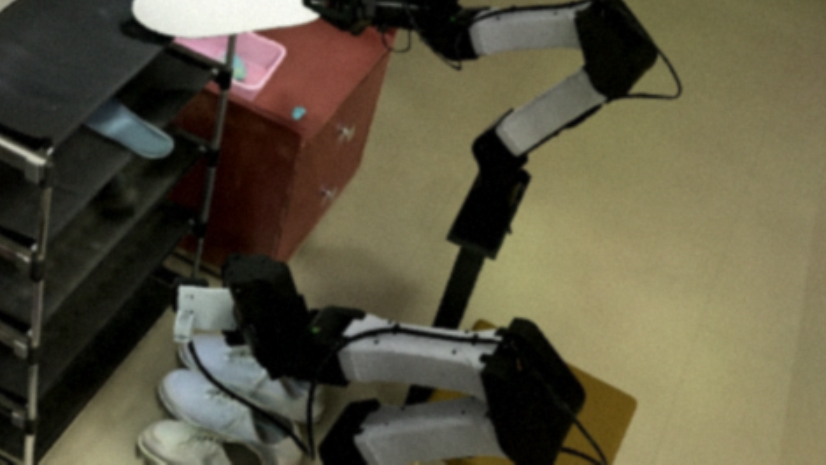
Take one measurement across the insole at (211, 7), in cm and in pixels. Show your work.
Real size ≈ 25.1 cm
Edges: (131, 7), (303, 7)
Size in pixels = 303 − 131 = 172 px
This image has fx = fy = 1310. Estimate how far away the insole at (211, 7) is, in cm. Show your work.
Depth = focal length × real size / size in pixels = 1310 × 25.1 / 172 = 191.2 cm
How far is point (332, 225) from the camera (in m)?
2.784
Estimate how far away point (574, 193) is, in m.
3.007
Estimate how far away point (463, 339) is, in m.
1.349
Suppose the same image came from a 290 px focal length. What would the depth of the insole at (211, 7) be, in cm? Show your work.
Depth = focal length × real size / size in pixels = 290 × 25.1 / 172 = 42.3 cm
